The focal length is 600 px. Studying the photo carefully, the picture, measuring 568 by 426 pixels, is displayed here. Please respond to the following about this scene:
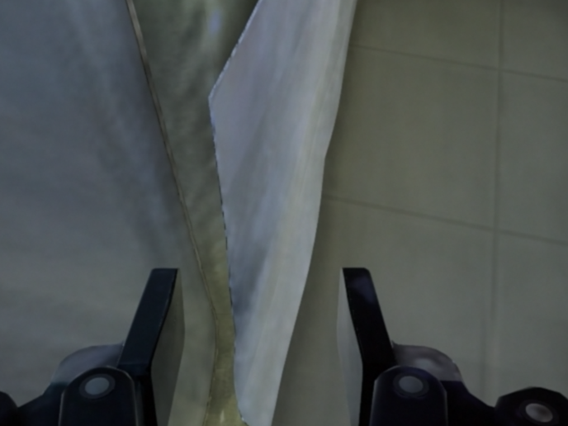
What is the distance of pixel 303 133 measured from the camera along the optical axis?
18.9 cm

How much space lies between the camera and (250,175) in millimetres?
125

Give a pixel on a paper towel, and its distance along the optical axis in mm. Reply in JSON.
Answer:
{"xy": [266, 135], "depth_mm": 132}

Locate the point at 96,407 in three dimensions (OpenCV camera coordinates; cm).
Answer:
(-3.0, 3.1, 9.8)

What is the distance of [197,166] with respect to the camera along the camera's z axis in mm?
137

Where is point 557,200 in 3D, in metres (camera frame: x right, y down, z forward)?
(0.141, -0.007, 0.315)

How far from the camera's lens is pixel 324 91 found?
0.856 feet

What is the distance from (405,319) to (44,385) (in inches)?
6.13

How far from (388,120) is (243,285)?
0.22 meters

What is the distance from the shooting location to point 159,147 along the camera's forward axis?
0.13m

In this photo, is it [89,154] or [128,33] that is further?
[89,154]

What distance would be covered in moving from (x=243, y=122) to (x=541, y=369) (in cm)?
22.2

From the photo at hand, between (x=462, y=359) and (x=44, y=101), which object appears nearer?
(x=44, y=101)

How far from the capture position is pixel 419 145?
1.084ft

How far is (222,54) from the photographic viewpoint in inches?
4.41

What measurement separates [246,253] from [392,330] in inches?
6.18

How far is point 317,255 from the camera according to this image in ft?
0.97

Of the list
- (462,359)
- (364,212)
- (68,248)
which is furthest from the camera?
(364,212)
